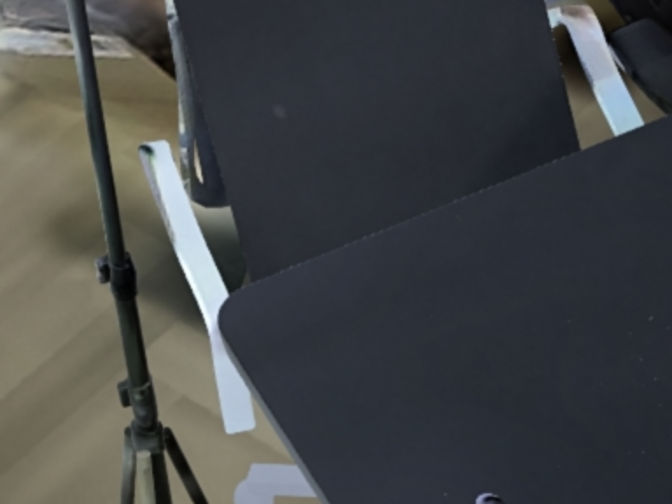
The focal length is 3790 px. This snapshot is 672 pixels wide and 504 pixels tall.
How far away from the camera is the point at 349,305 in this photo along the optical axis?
4280 mm

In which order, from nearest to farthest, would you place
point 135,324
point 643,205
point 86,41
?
1. point 86,41
2. point 135,324
3. point 643,205

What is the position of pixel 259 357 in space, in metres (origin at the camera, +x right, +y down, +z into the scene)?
(-0.085, 0.118, 4.237)

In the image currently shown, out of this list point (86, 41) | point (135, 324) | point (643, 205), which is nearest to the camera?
point (86, 41)

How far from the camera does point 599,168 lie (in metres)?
4.392

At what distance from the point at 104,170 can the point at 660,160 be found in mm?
779

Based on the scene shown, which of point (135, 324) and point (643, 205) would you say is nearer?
point (135, 324)

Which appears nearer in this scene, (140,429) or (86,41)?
(86,41)

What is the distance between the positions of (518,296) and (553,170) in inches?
8.02

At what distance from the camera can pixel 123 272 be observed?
4.008 meters

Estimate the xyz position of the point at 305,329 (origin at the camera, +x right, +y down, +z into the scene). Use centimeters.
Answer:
(-3.4, 8.7, 426.0)

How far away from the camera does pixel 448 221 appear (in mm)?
4357

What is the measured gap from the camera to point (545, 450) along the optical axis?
13.441 feet

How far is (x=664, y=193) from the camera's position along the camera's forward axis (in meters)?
4.352

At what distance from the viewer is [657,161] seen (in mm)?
4390

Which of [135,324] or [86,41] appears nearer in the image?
[86,41]

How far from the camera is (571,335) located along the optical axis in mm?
4212

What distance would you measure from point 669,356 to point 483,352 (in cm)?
20.5

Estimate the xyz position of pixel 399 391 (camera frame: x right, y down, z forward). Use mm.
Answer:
(70, 153, 4180)

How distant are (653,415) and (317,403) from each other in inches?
14.58

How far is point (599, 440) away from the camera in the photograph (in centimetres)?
409.9

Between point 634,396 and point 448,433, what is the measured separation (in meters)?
0.207

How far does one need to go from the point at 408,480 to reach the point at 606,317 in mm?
314
